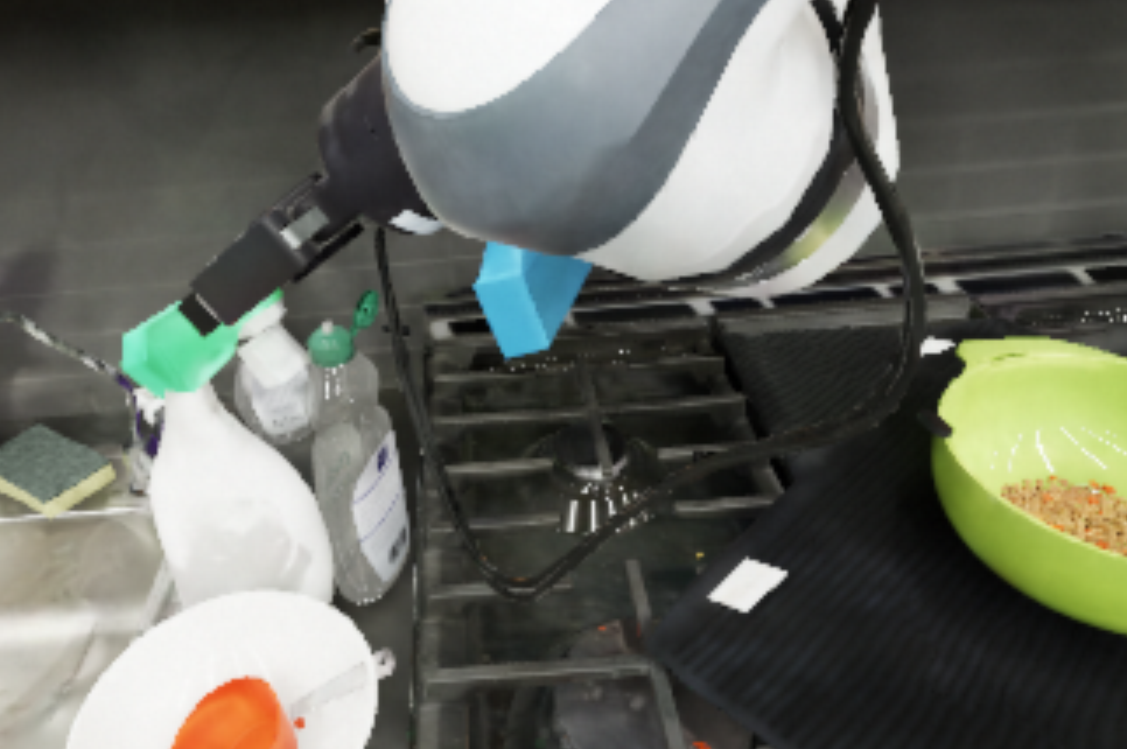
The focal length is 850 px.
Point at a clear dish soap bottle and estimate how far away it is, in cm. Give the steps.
Position in the image: (365, 432)
Opposite edges: (312, 454), (394, 442)
Apparent size = √((394 − 312)² + (454 − 442)²) = 83 px
Physical size ≈ 6.2 cm
Distance from the camera = focal length × physical size ÷ apparent size = 850 × 6.2 ÷ 83 = 63.5 cm
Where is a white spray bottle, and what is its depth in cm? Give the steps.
Position in the image: (250, 488)
Opposite edges: (157, 528), (304, 479)
Apparent size = √((304 − 157)² + (528 − 479)²) = 155 px
Physical size ≈ 9.9 cm
Distance from the camera = focal length × physical size ÷ apparent size = 850 × 9.9 ÷ 155 = 54.3 cm
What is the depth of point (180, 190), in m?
0.78
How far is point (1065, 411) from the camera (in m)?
0.55
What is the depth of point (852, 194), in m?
0.25
